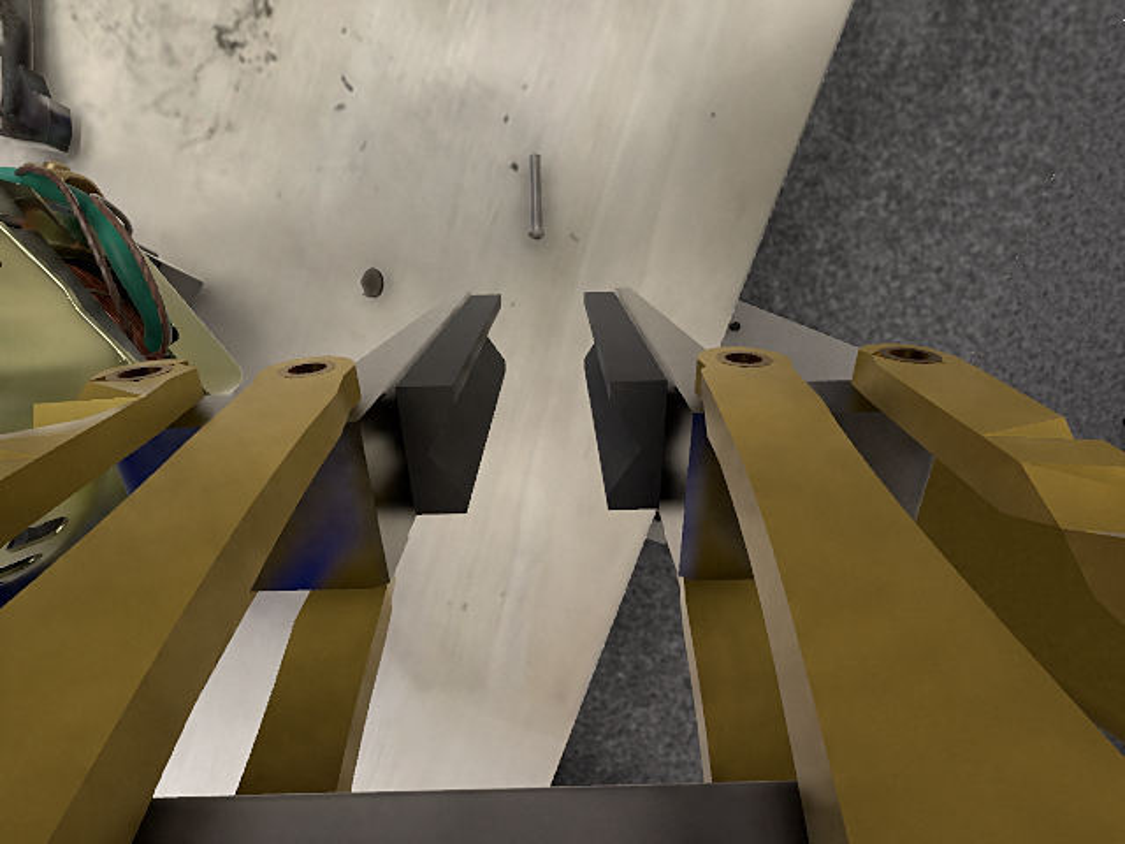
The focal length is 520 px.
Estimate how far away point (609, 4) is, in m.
0.171
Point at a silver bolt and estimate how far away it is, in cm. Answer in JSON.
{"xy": [533, 174], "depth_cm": 17.2}
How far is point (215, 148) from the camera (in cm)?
17.4
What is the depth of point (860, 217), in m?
0.900
